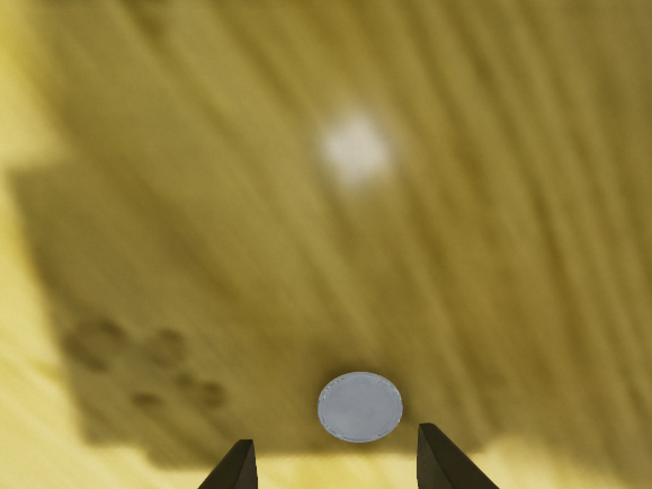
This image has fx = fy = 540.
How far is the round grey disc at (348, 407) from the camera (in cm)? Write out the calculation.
True size ≈ 2.0 cm
Edges: (317, 407), (402, 407)
Size in pixels = 402 - 317 = 85 px
Depth = focal length · true size / size in pixels = 540 · 2.0 / 85 = 12.7 cm
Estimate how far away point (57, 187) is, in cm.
10.5
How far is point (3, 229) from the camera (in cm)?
10.9
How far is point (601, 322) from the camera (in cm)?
11.6
